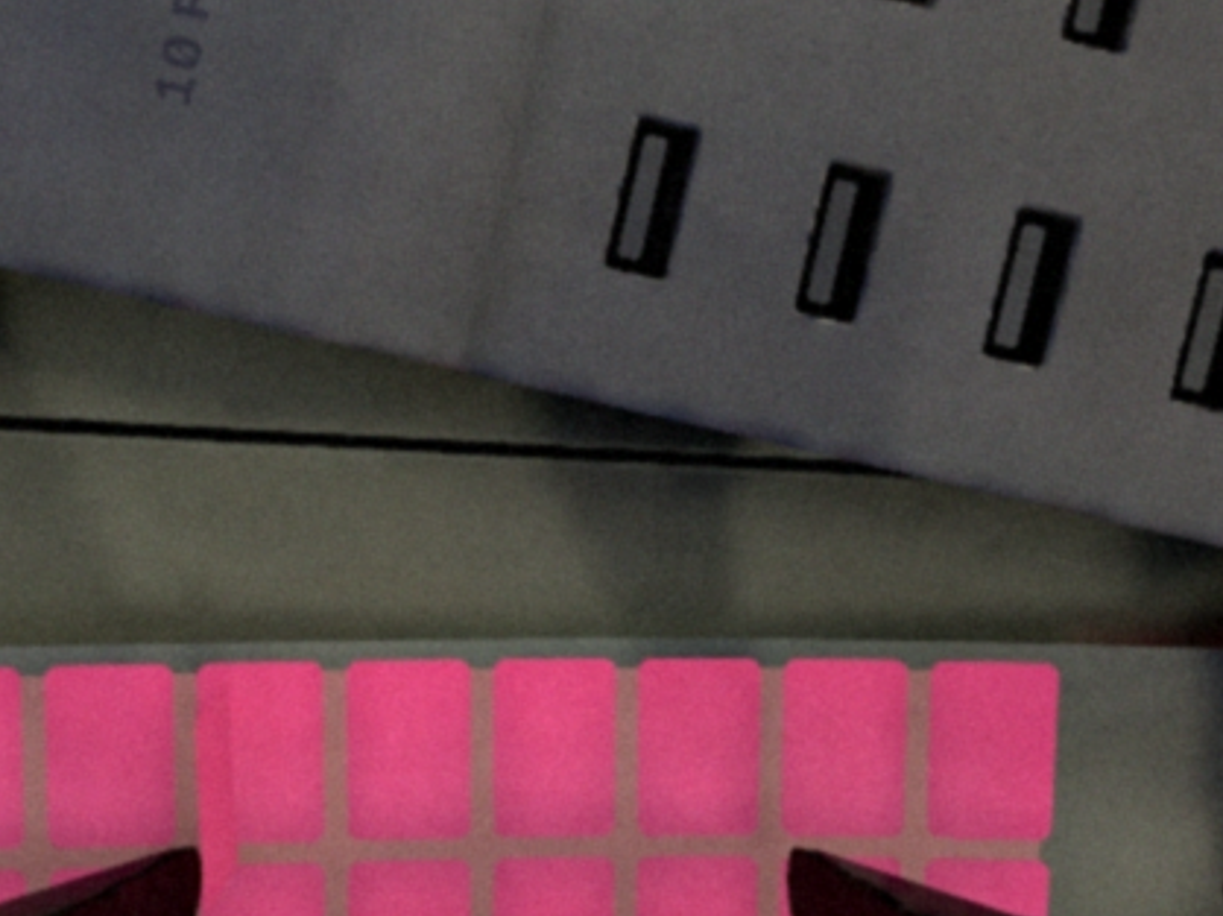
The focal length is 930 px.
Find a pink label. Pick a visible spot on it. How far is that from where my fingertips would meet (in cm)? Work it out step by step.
Where the fingertips would meet: pixel (494, 874), depth ≈ 9.4 cm
Pink label: pixel (220, 835), depth ≈ 9.1 cm
Forward = object depth - fingertip depth = 9.1 - 9.4 = -0.3 cm
Right of the fingertips ≈ -2.7 cm
Down from the fingertips ≈ -0.5 cm
Total distance = √(forward² + right² + down²) = √((-0.3)² + (-2.7)² + (-0.5)²) = 2.8 cm
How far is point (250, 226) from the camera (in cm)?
6.5
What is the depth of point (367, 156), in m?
0.067
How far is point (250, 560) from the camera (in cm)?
9.9
